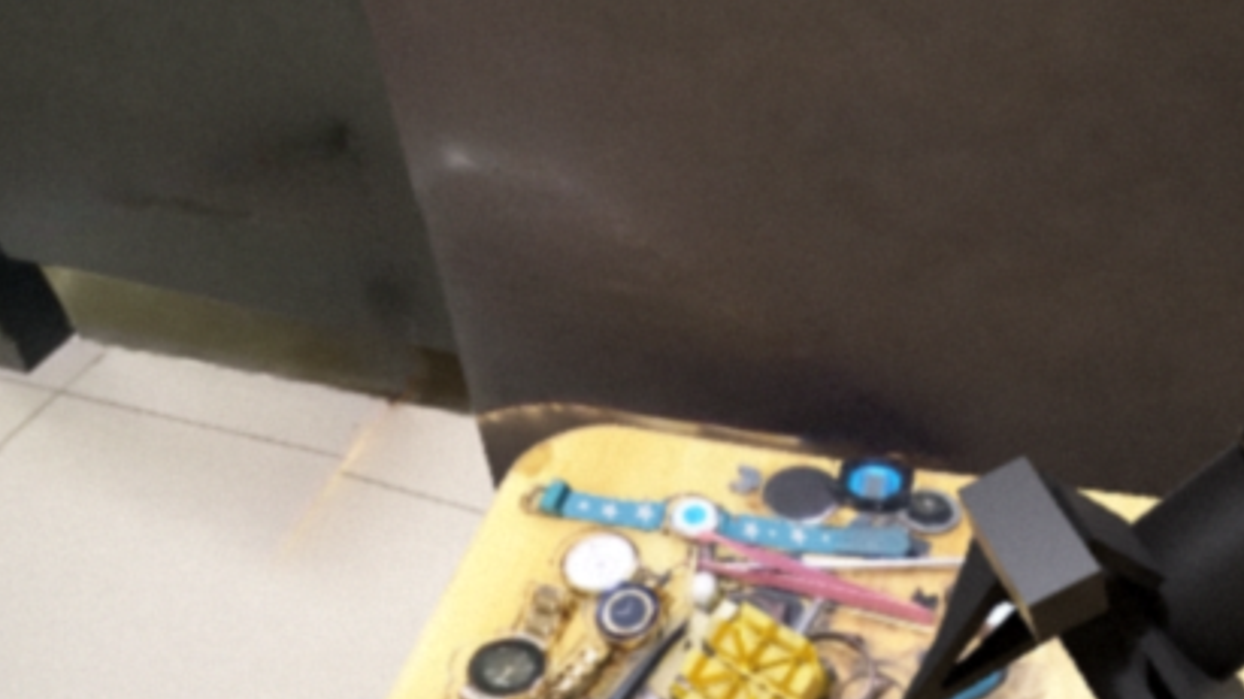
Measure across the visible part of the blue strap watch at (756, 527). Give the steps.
Real size ≈ 13.0 cm
Edge pixels: (669, 519), (910, 543)
Size in the image = √((910 − 669)² + (543 − 519)²) = 242 px
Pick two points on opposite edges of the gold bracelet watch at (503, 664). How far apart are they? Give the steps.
Real size ≈ 4.0 cm
Edge pixels: (475, 650), (547, 686)
Size in the image = √((547 − 475)² + (686 − 650)²) = 80 px
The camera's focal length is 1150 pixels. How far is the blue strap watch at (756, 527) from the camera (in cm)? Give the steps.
Distance = focal length × real size ÷ size in the image = 1150 × 13.0 ÷ 242 = 61.8 cm
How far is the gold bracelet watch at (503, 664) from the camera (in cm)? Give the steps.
Distance = focal length × real size ÷ size in the image = 1150 × 4.0 ÷ 80 = 57.5 cm
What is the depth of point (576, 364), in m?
0.78
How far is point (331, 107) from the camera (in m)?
0.87
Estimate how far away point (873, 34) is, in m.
0.56
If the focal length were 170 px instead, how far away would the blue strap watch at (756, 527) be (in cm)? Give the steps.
Distance = focal length × real size ÷ size in the image = 170 × 13.0 ÷ 242 = 9.1 cm
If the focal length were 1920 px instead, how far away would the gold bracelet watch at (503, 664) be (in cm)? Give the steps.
Distance = focal length × real size ÷ size in the image = 1920 × 4.0 ÷ 80 = 96.0 cm
